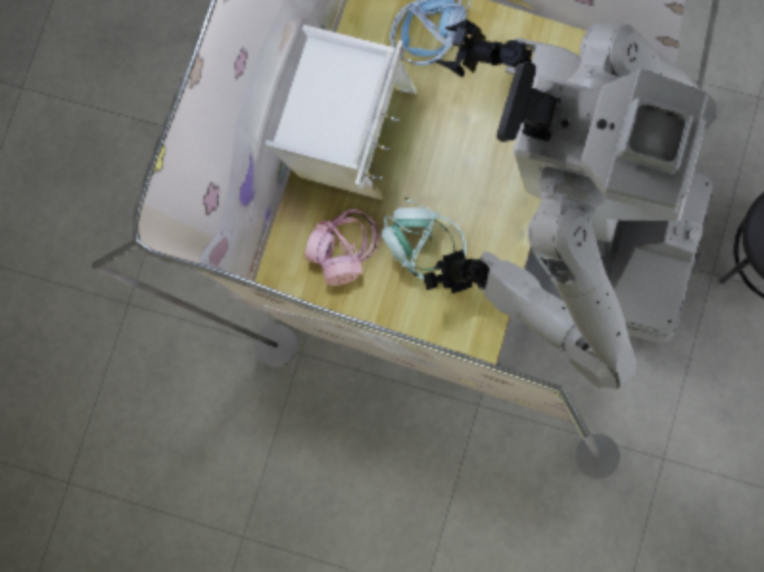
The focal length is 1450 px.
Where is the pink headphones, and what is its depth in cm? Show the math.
Position in the image: (325, 242)
Opposite edges: (321, 264), (374, 220)
Size in the image = sqrt((374 - 321)^2 + (264 - 220)^2) = 69 px
Actual size ≈ 18.5 cm
Distance = focal length * actual size / size in the image = 1450 * 18.5 / 69 = 388.8 cm
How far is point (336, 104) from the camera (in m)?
3.683
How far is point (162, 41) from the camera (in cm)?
490.9
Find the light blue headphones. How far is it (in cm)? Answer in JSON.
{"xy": [430, 4], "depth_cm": 397.0}
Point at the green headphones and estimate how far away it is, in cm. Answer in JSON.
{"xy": [392, 237], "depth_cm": 378.6}
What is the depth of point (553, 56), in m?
3.605
